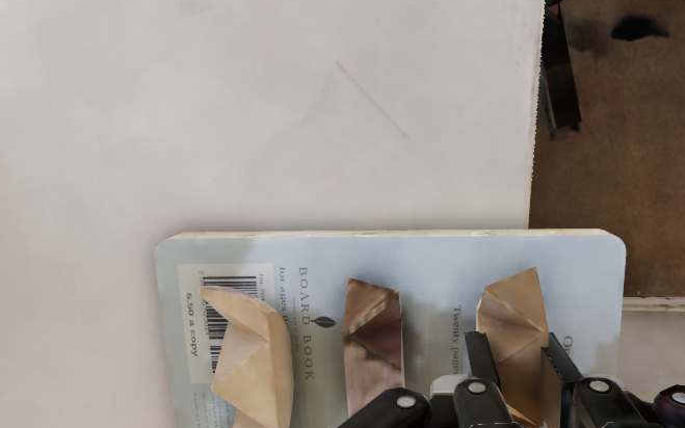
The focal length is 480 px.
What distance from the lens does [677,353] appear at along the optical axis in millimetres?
892

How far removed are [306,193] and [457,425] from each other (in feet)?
0.38

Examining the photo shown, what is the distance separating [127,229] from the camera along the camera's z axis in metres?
0.21

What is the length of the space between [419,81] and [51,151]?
14.6 cm

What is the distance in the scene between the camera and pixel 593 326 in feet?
0.57

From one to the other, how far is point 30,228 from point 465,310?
178 millimetres

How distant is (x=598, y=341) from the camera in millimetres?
173

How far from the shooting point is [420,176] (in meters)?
0.19

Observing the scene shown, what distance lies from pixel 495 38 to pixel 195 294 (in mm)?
150

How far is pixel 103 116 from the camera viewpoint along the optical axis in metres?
0.21

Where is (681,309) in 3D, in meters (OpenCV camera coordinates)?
(0.890, 0.247, 1.108)

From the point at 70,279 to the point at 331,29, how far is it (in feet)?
0.49

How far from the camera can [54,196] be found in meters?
0.22

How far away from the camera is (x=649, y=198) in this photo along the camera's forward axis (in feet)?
3.79

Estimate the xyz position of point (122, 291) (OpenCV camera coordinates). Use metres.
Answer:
(-0.088, 0.034, 0.219)

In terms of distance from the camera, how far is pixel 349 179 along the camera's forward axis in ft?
0.64

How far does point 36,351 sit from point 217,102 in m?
0.14

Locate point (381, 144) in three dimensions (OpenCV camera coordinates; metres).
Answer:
(0.018, -0.026, 0.192)
